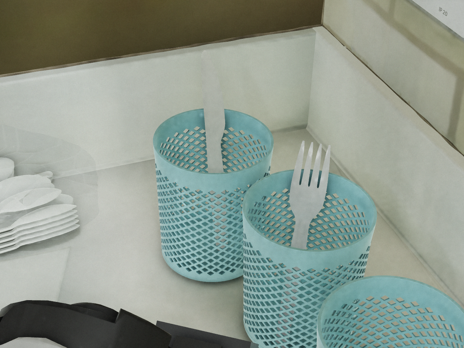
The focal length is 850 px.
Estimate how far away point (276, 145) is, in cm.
84.2
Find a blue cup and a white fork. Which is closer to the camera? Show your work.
Blue cup: pixel (449, 313), depth ≈ 51.5 cm
White fork: pixel (313, 200), depth ≈ 61.3 cm
Comparison: 51.5 < 61.3
Closer: blue cup
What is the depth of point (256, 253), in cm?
56.9
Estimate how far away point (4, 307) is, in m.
0.229
